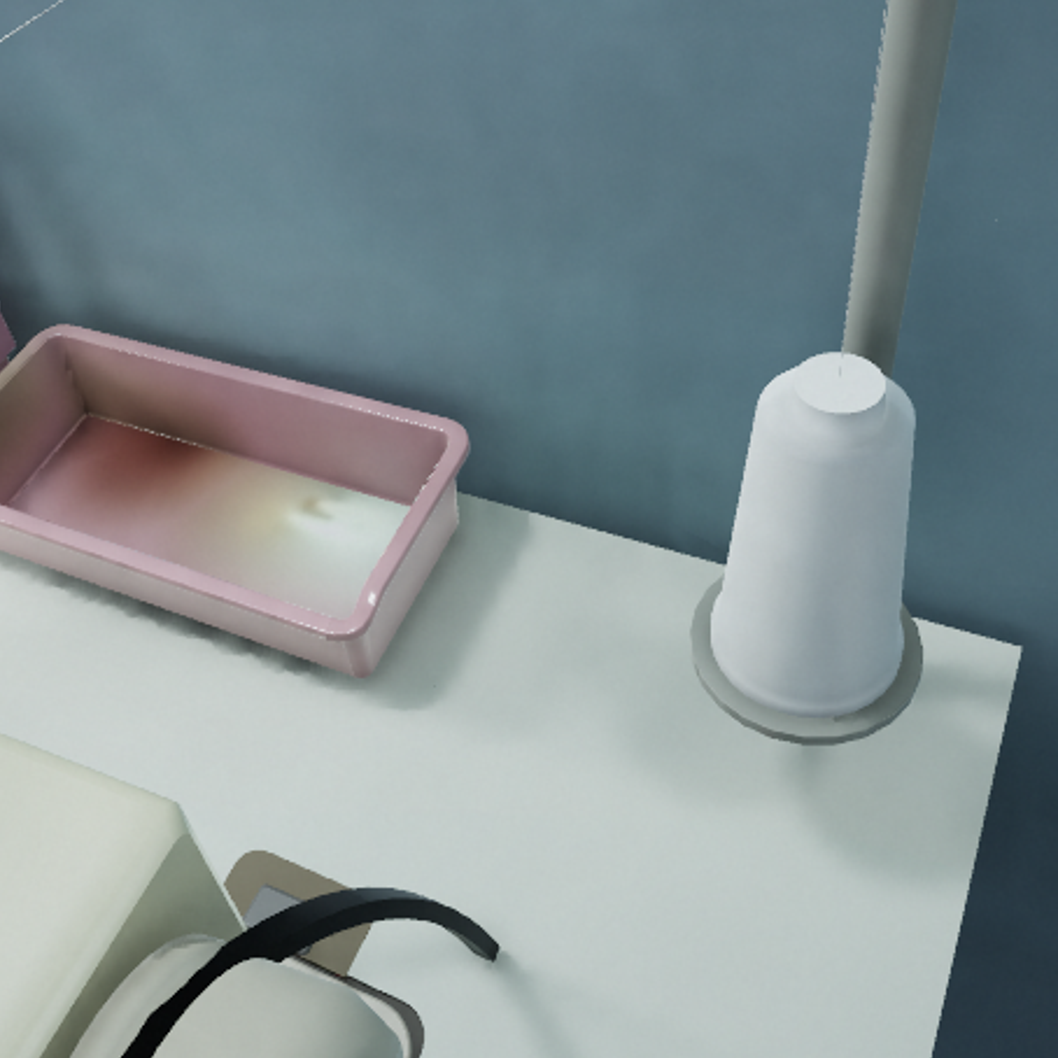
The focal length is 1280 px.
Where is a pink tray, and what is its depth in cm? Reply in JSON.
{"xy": [245, 516], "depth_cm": 62.9}
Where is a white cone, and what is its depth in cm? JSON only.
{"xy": [851, 434], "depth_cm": 34.8}
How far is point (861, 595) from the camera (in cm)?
38.1
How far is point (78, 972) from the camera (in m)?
0.258
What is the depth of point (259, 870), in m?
0.503
